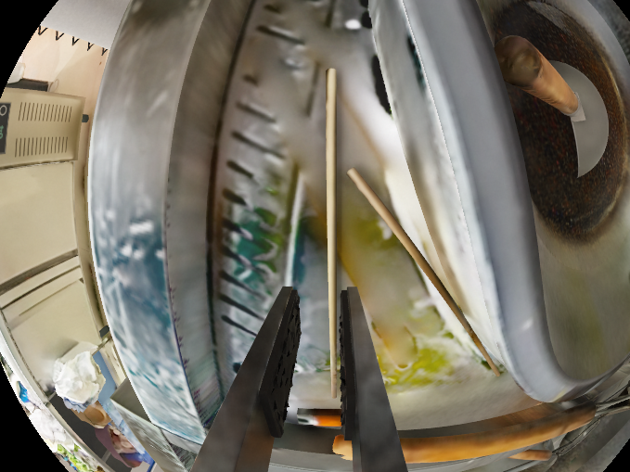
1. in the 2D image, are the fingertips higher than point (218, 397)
Yes.
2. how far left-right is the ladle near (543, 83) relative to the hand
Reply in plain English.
The left/right displacement of the ladle near (543, 83) relative to the tool tip is 13.1 cm right.
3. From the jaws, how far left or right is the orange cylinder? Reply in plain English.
To be in line with the orange cylinder, the fingertips should slide 0.5 cm right.
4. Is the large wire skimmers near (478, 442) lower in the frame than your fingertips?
Yes.
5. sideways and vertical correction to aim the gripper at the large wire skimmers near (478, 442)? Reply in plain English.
In the plane normal to the approach direction, the tool must move to align with the large wire skimmers near (478, 442) by 14.1 cm right and 17.5 cm down.
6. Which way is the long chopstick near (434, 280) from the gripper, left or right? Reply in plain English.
Relative to my fingers, the long chopstick near (434, 280) is on my right.
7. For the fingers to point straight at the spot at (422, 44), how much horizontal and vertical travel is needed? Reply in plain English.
Depth aside, aligning with the spot at (422, 44) needs a move of 4.1 cm right and 10.9 cm up.
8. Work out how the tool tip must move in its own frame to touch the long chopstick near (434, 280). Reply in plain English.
In the gripper frame, the offset from the fingertips to the long chopstick near (434, 280) is 7.6 cm right, 1.8 cm down and 6.3 cm forward.
